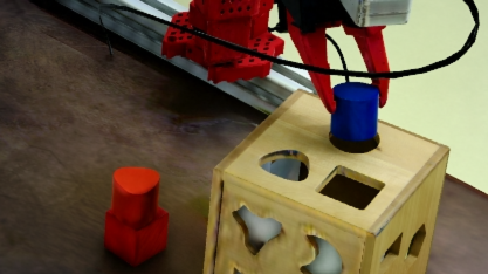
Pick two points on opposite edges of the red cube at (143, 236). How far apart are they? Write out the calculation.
True size ≈ 5.1 cm
Endpoints: (104, 236), (167, 236)
Size in pixels = 167 - 104 = 63 px
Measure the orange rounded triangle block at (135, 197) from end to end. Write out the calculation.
True size ≈ 4.9 cm
Endpoints: (133, 228), (137, 167)
Size in pixels = sqrt((137 - 133)^2 + (228 - 167)^2) = 61 px
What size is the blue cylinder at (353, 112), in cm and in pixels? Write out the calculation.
True size ≈ 4.7 cm
Endpoints: (353, 140), (355, 82)
Size in pixels = sqrt((355 - 353)^2 + (140 - 82)^2) = 58 px
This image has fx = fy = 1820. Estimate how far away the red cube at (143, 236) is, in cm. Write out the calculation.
Distance from the camera = focal length * true size / size in pixels = 1820 * 5.1 / 63 = 147.3 cm
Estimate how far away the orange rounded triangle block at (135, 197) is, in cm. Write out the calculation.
Distance from the camera = focal length * true size / size in pixels = 1820 * 4.9 / 61 = 146.2 cm
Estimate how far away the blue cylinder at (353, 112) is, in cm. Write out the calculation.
Distance from the camera = focal length * true size / size in pixels = 1820 * 4.7 / 58 = 147.5 cm
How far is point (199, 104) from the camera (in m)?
1.68
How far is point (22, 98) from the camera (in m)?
1.65
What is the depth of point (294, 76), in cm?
167.3
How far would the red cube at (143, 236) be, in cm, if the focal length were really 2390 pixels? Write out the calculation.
Distance from the camera = focal length * true size / size in pixels = 2390 * 5.1 / 63 = 193.5 cm
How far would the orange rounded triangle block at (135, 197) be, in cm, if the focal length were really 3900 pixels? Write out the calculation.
Distance from the camera = focal length * true size / size in pixels = 3900 * 4.9 / 61 = 313.3 cm
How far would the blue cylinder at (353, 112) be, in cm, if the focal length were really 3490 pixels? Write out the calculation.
Distance from the camera = focal length * true size / size in pixels = 3490 * 4.7 / 58 = 282.8 cm
